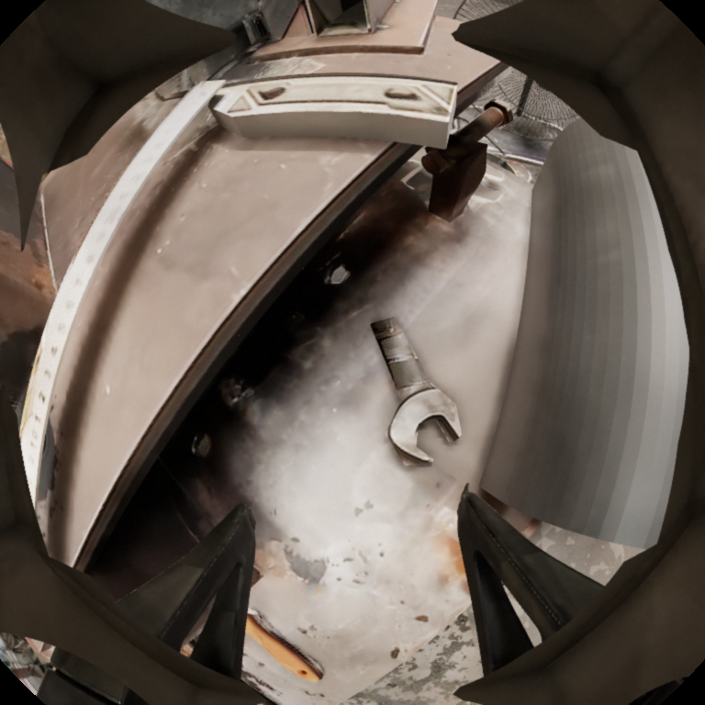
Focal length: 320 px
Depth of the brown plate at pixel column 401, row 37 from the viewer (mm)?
around 135 mm
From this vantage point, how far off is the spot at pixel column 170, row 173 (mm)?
around 134 mm
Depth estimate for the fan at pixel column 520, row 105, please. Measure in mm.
around 896 mm
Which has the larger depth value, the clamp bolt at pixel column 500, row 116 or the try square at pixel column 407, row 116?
the clamp bolt
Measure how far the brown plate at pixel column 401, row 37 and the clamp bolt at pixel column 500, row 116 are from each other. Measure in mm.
around 139 mm
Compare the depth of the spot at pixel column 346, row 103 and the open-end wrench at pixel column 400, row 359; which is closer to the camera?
the spot at pixel column 346, row 103
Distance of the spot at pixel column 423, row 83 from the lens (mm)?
around 103 mm
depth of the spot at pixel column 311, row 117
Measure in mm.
around 109 mm
